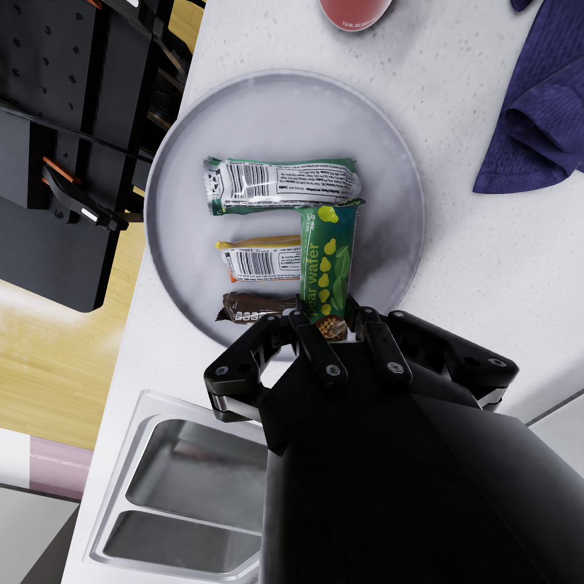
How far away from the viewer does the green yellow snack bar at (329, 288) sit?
It's about 14.5 cm away.
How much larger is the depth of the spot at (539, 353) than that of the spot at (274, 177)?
The spot at (539, 353) sits 10.5 cm further back.
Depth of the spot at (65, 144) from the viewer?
That's 20.4 cm.
